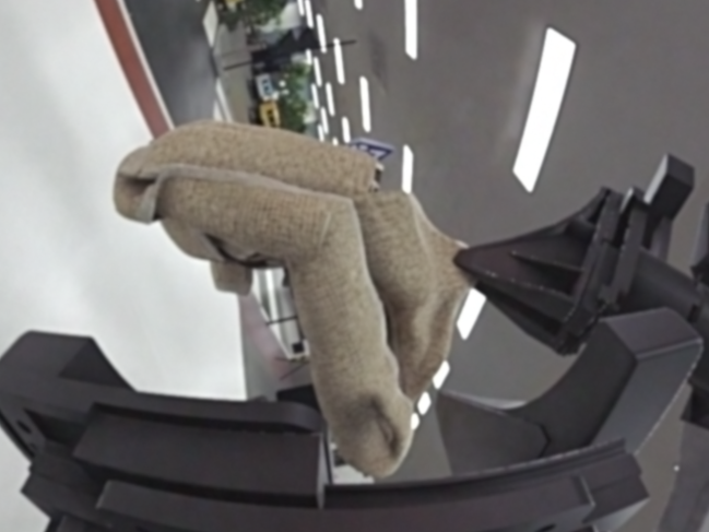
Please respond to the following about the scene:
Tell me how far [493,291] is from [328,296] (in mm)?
125

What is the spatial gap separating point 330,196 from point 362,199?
2.7cm

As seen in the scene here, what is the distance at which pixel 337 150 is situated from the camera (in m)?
0.178

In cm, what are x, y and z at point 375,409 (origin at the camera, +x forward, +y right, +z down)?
(16.8, 1.0, 6.8)

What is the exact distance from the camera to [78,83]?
299 millimetres

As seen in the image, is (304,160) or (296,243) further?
(304,160)

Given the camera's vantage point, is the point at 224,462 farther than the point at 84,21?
No

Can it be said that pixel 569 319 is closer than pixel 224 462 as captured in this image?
No

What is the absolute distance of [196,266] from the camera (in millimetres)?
640

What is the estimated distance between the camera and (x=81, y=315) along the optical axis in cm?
27.3

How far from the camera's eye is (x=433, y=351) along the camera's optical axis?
0.202 meters

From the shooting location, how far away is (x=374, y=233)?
0.171m

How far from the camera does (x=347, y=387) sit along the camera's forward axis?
15.4cm

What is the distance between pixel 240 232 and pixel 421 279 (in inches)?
3.65

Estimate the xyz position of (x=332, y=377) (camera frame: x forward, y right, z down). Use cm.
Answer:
(15.3, -0.9, 4.7)

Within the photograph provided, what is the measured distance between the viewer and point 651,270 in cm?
16.9
